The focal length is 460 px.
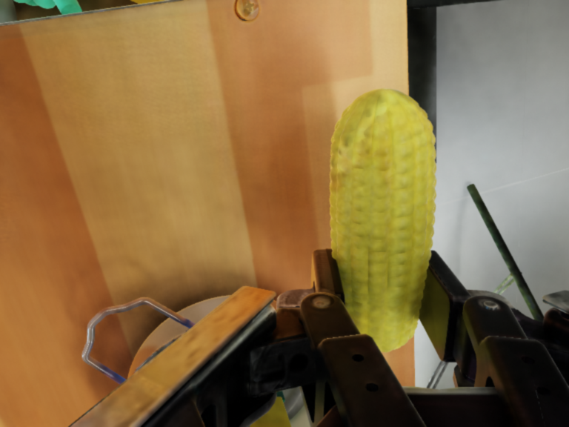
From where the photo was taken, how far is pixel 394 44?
0.592 ft

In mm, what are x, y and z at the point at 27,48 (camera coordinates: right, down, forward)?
(-84, -54, 151)

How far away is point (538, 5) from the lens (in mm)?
806

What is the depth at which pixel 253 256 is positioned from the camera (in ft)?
0.656

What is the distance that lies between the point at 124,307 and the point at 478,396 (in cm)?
12.2

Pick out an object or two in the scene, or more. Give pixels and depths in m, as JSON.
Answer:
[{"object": "yellow long toy", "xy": [380, 201], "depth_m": 0.133}]

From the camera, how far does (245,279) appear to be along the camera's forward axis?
20.3cm

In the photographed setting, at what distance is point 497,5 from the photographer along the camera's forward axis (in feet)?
2.585

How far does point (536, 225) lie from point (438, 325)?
0.989 m

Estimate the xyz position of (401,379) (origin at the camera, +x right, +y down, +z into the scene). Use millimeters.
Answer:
(64, 90, 250)

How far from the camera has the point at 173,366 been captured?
89mm

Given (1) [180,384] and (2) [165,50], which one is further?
(2) [165,50]

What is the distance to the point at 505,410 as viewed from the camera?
0.085 metres

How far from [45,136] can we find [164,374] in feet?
0.370

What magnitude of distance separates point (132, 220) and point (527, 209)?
97.8cm

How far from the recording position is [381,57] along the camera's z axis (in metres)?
0.181

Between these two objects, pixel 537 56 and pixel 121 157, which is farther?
pixel 537 56

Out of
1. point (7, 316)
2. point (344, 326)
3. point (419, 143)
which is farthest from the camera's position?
point (7, 316)
